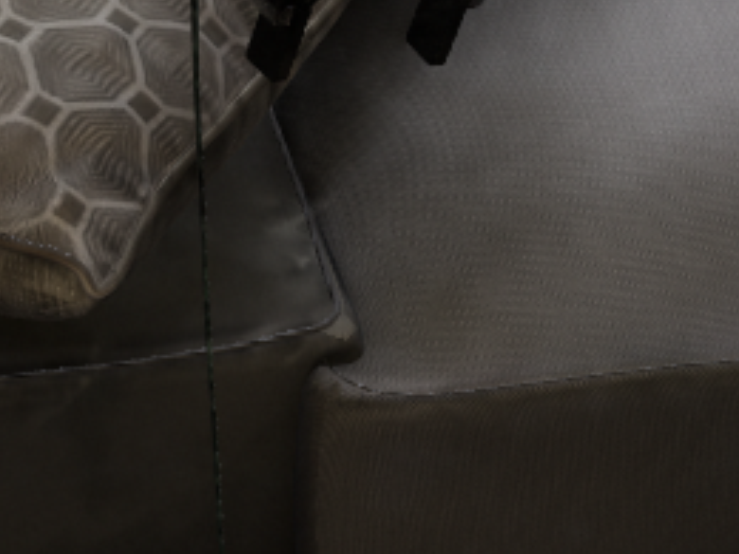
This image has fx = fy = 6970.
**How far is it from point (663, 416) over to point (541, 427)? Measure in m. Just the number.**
0.06

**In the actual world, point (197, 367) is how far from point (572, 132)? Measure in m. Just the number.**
0.22

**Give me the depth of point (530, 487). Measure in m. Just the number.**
3.12

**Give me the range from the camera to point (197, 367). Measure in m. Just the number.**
3.07

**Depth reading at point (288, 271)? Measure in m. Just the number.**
3.10

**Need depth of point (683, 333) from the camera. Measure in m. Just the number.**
3.11

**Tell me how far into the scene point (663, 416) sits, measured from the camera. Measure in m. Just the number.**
3.11

